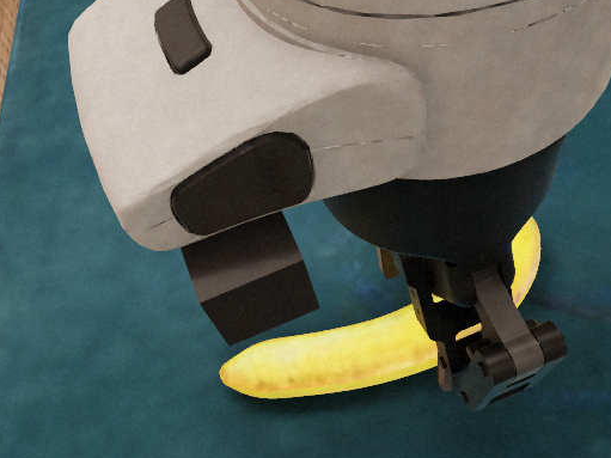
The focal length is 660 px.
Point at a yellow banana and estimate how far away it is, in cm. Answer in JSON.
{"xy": [377, 360], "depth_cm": 31.6}
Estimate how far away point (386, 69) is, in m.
0.119
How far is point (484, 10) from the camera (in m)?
0.109
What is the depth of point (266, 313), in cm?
16.1
